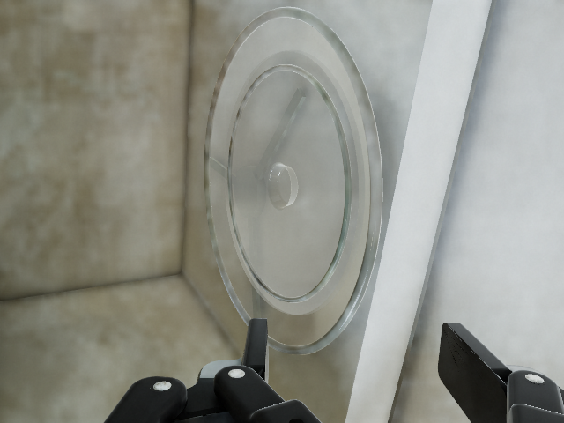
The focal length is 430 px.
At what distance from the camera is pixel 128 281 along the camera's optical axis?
0.53 meters

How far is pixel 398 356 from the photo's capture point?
0.28m

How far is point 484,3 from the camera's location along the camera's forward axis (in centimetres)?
21.5

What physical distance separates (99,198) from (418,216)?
36.5cm

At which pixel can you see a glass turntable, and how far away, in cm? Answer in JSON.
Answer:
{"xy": [278, 166], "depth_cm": 30.2}

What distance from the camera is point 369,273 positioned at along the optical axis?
0.22 meters

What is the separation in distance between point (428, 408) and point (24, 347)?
0.35 metres

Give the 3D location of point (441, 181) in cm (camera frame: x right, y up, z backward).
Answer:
(9.0, 1.7, -24.4)

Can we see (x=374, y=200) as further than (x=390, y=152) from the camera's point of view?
No

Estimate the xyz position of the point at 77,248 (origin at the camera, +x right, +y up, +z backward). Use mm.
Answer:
(-231, -42, -483)

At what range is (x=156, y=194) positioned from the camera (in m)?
0.51

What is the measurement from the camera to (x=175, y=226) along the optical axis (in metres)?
0.53

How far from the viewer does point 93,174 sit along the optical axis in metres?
0.47

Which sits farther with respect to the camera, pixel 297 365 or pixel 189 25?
pixel 189 25

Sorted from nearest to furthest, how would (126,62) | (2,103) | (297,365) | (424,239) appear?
(424,239)
(297,365)
(2,103)
(126,62)

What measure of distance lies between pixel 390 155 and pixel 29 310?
415mm

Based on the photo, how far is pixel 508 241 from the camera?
230 mm

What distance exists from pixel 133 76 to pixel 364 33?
0.30 m
